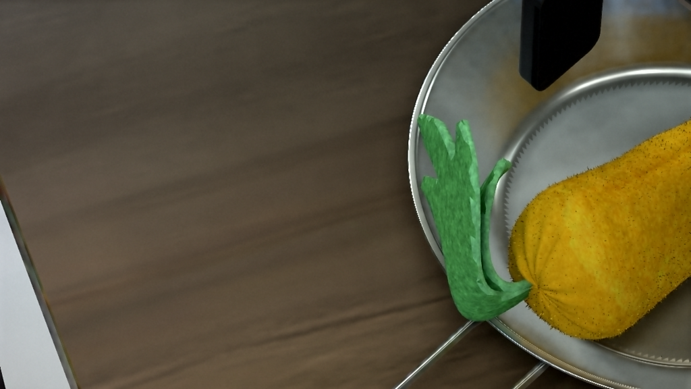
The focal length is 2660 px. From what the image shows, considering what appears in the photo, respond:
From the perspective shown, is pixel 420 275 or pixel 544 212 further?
pixel 420 275

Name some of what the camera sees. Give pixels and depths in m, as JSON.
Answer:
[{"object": "yellow toy", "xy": [642, 240], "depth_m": 0.612}]

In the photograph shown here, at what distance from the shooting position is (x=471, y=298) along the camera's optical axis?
0.615 m

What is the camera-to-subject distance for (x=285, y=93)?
0.690 metres

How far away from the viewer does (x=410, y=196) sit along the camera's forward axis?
0.673m

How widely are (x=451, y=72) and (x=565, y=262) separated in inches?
3.16

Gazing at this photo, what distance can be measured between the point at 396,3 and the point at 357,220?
0.071 m

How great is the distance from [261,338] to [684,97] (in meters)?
0.132

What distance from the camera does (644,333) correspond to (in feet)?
2.130

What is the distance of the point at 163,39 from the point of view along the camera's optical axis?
699mm

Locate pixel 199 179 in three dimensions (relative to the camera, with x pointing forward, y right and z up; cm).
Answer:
(67.3, -3.7, 0.4)

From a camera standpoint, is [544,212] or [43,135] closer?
[544,212]

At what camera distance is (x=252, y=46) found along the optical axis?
0.699 meters

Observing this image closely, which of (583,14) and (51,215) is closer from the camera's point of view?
(583,14)

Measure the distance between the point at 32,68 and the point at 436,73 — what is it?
0.108 meters

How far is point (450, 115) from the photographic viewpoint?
666mm

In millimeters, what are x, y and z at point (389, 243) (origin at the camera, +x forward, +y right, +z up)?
(664, 11, -12)

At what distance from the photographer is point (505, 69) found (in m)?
0.680
